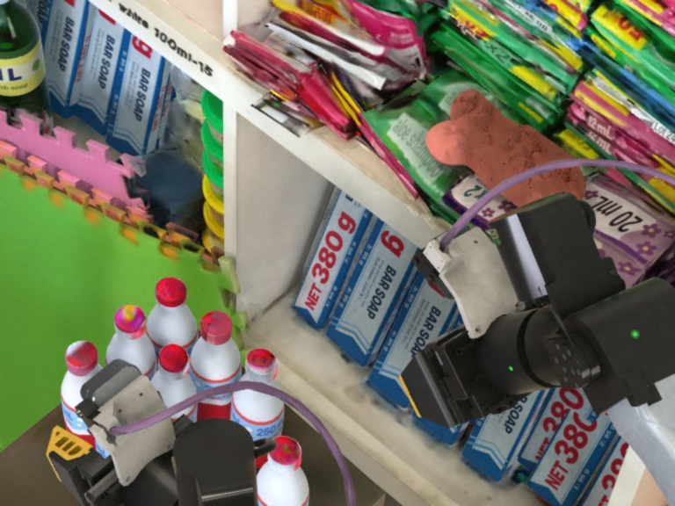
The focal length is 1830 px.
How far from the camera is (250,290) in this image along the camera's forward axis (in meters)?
2.151

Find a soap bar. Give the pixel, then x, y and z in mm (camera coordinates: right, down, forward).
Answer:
(562,459), at (254, 232, 2063)

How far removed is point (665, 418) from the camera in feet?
3.718

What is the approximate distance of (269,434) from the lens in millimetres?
1573

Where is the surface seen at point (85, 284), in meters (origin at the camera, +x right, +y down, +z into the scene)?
(-0.311, 0.039, 2.263)

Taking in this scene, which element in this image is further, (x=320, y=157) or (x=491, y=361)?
(x=320, y=157)

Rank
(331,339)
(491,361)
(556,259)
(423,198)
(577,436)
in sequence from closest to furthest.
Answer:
(556,259), (491,361), (423,198), (577,436), (331,339)

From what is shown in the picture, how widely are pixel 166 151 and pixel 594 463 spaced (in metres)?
0.638

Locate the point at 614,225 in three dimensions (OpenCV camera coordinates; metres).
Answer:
(0.252, -0.025, 1.663)

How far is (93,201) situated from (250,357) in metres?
0.722

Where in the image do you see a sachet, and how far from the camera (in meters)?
[314, 95], 1.712 meters

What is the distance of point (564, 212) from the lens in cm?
120.2

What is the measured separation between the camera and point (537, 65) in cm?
168.0

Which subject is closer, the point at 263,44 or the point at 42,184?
the point at 263,44

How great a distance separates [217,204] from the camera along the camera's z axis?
213.2 centimetres

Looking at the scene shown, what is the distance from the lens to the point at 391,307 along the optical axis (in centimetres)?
212.4

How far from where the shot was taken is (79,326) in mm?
2330

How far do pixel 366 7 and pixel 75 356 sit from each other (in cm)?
46.3

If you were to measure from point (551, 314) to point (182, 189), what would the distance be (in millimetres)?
1014
